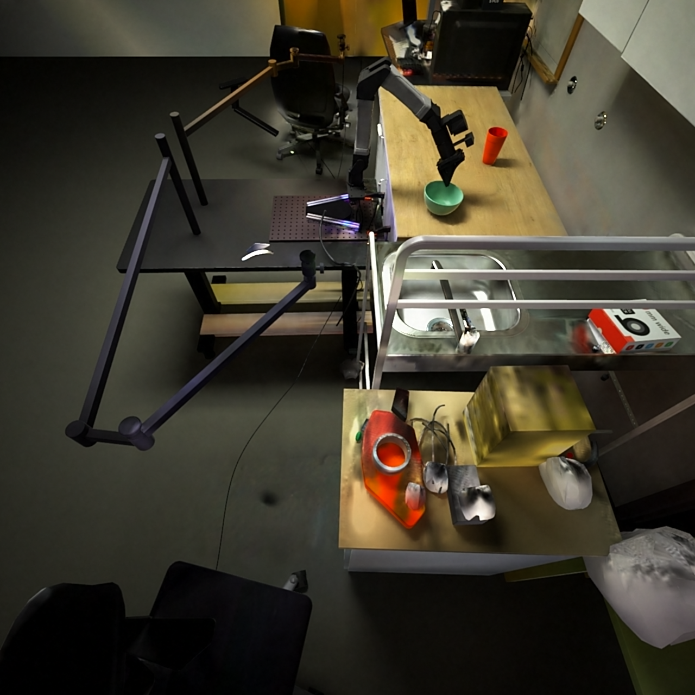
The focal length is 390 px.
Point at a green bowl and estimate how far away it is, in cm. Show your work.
Pixel: (444, 197)
Endpoints: (424, 197), (463, 197)
Span in the image = 463 - 424 = 39 px
True span: about 14.9 cm
Distance = focal length * true span / span in the image = 390 * 14.9 / 39 = 149.0 cm
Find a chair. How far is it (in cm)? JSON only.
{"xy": [314, 96], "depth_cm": 270.1}
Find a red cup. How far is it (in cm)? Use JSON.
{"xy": [497, 138], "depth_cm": 160.4}
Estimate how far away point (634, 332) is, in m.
1.107
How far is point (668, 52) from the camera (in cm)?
108.7
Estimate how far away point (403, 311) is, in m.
1.450
